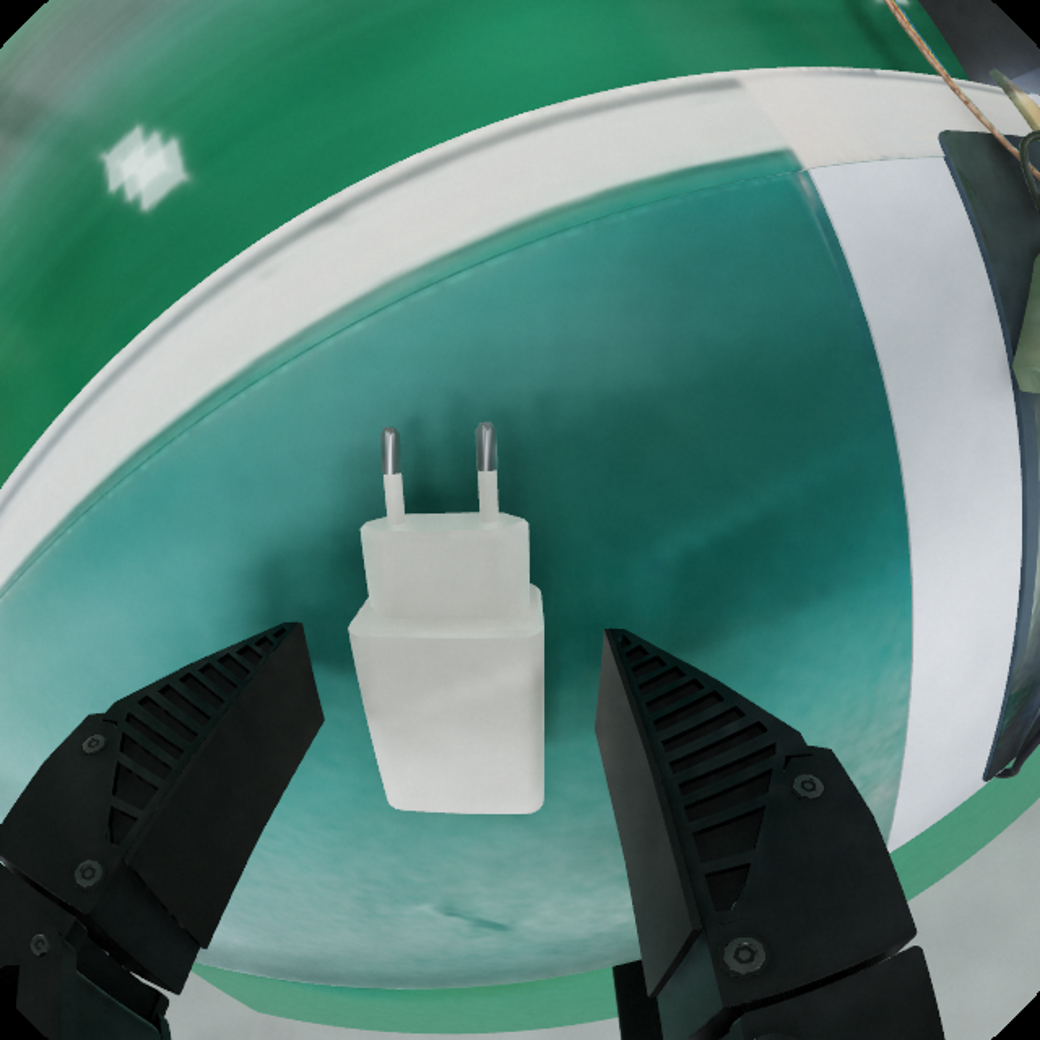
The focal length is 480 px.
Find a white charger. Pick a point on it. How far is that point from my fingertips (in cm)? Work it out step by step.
Where the fingertips would meet: at (454, 668), depth ≈ 10.5 cm
White charger: at (447, 641), depth ≈ 8.7 cm
Forward = object depth - fingertip depth = 8.7 - 10.5 = -1.8 cm
Right of the fingertips ≈ 0.1 cm
Down from the fingertips ≈ -1.1 cm
Distance = √(forward² + right² + down²) = √((-1.8)² + 0.1² + (-1.1)²) = 2.1 cm
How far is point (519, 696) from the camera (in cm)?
9.1
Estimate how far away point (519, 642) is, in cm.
8.7
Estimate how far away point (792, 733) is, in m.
0.061
